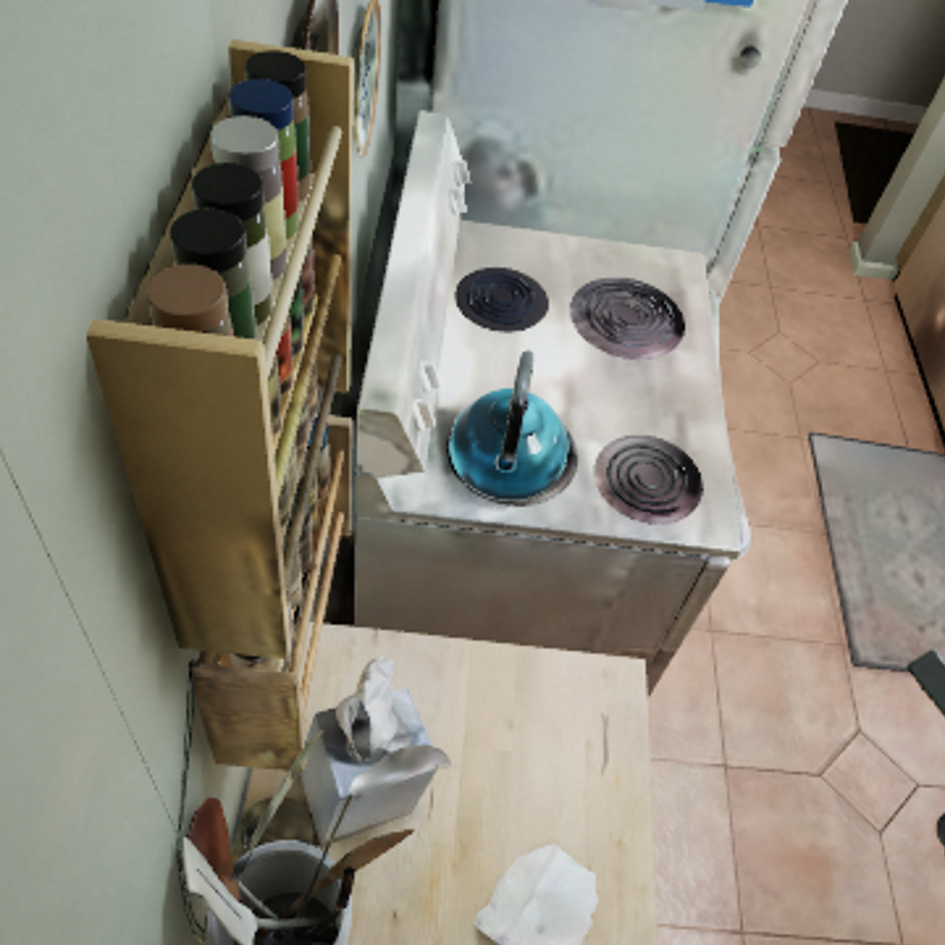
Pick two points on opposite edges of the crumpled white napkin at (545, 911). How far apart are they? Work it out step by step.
Actual size ≈ 11.9 cm
Opposite edges: (501, 877), (582, 939)
Size in the image = √((582 - 501)² + (939 - 877)²) = 102 px
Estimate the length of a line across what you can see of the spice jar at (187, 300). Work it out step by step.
Actual size ≈ 4.3 cm
Opposite edges: (147, 300), (227, 300)
Size in the image = 227 - 147 = 80 px
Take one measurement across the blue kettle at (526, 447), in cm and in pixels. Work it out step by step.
Actual size ≈ 18.8 cm
Opposite edges: (478, 396), (558, 480)
Size in the image = √((558 - 478)² + (480 - 396)²) = 116 px
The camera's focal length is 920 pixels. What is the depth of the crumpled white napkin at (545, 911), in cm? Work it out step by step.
Distance = focal length × actual size / size in the image = 920 × 11.9 / 102 = 107.3 cm
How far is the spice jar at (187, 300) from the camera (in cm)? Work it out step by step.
Distance = focal length × actual size / size in the image = 920 × 4.3 / 80 = 49.5 cm
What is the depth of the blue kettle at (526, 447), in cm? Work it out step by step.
Distance = focal length × actual size / size in the image = 920 × 18.8 / 116 = 149.1 cm
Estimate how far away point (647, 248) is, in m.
1.969
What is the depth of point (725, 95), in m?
1.777
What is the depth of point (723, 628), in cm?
247.8
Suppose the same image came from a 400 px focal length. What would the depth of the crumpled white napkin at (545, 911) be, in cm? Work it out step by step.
Distance = focal length × actual size / size in the image = 400 × 11.9 / 102 = 46.7 cm
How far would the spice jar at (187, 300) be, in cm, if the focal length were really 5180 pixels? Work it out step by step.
Distance = focal length × actual size / size in the image = 5180 × 4.3 / 80 = 278.4 cm
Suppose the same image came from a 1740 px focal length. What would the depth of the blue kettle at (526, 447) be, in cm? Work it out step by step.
Distance = focal length × actual size / size in the image = 1740 × 18.8 / 116 = 282.0 cm
